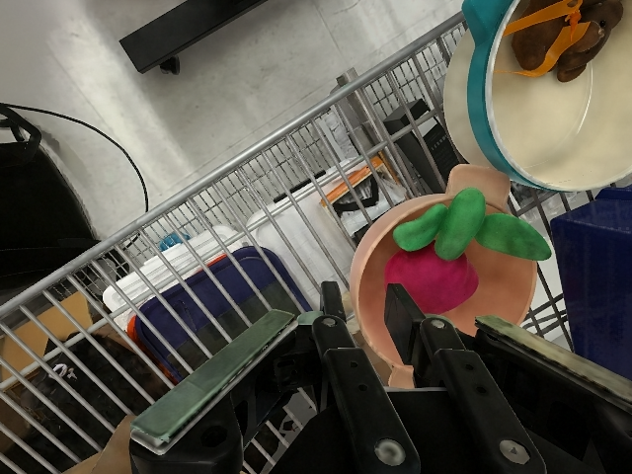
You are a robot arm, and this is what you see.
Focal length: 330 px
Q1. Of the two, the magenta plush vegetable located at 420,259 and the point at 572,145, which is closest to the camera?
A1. magenta plush vegetable located at 420,259

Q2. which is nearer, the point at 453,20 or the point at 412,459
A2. point at 412,459

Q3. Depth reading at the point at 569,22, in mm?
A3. 208

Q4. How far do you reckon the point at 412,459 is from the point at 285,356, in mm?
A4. 55

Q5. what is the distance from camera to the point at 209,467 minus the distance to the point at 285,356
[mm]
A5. -44

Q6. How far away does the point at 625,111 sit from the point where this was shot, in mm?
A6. 219

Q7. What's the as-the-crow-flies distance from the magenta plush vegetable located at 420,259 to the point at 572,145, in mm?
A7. 151

